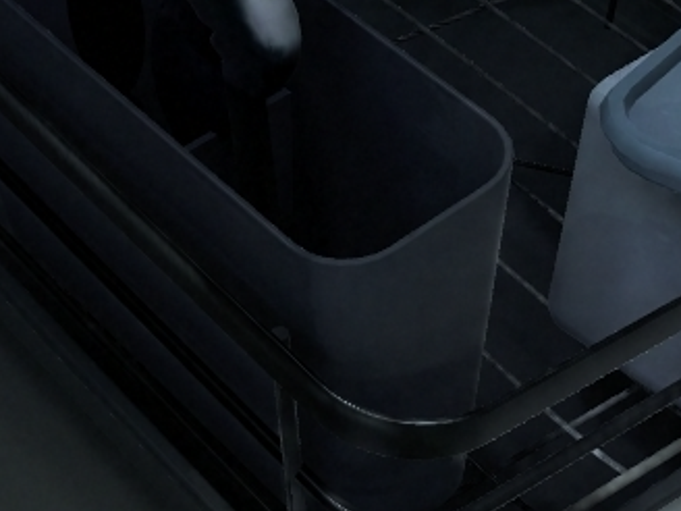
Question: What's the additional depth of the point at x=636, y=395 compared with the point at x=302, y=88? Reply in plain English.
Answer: 90 millimetres more distance.

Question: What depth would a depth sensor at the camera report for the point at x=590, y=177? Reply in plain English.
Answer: The depth is 453 millimetres.

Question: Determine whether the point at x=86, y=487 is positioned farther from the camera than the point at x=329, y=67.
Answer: Yes.

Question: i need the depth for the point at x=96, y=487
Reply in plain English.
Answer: About 499 millimetres.

